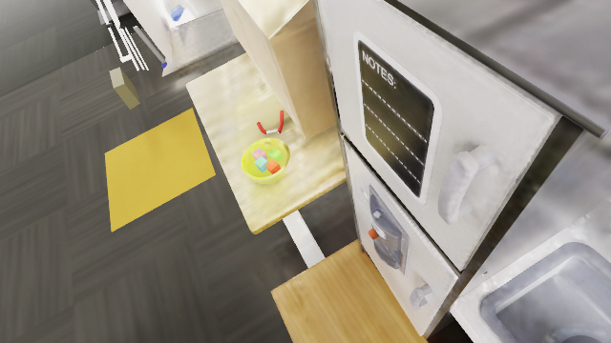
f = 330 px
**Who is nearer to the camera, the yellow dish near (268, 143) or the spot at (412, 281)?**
The spot at (412, 281)

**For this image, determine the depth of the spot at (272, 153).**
842 mm

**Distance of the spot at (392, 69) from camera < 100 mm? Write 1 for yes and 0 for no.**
0

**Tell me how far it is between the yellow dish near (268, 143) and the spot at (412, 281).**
484 mm

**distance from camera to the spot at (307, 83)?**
745 mm

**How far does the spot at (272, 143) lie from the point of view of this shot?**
871 mm

